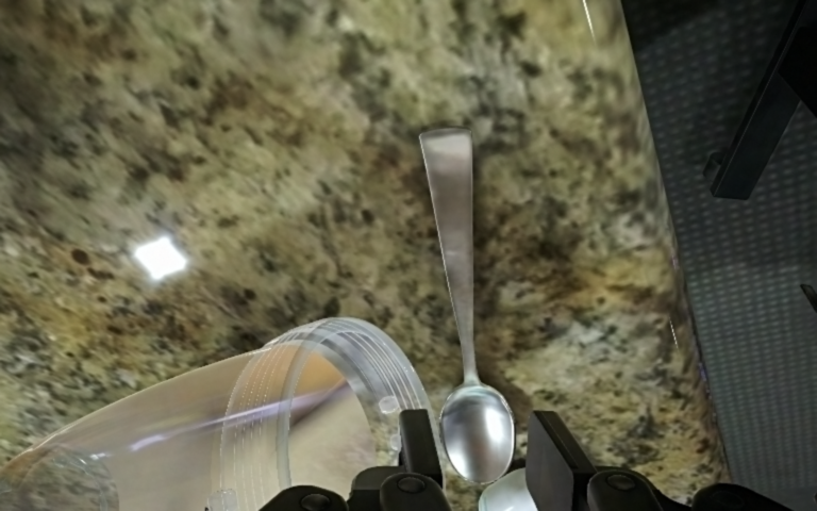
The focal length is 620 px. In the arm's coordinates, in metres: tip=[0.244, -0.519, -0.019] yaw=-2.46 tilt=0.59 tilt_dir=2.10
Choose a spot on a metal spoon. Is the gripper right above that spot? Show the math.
Metal spoon: pixel (485, 431)
Spot straight below the gripper: (473, 267)
Gap right in the picture ≈ 0.017 m
Gap up in the picture ≈ -0.092 m
Picture right, in the arm's axes = (cos(yaw), sin(yaw)) = (cos(-2.46), sin(-2.46)) = (-0.777, -0.630)
Picture up, in the arm's axes = (-sin(yaw), cos(yaw)) = (0.630, -0.777)
Move = gap right * picture right + gap up * picture up = 0.017 * (-0.777, -0.630) + (-0.092) * (0.630, -0.777) = (-0.071, 0.061) m
Target = tip + move = (0.244, -0.519) + (-0.071, 0.061) = (0.173, -0.458) m
Distance to move = sqrt((-0.071)^2 + 0.061^2) = 0.094 m
Lined up (within 0.02 m)? 0.094 >= 0.02, so no
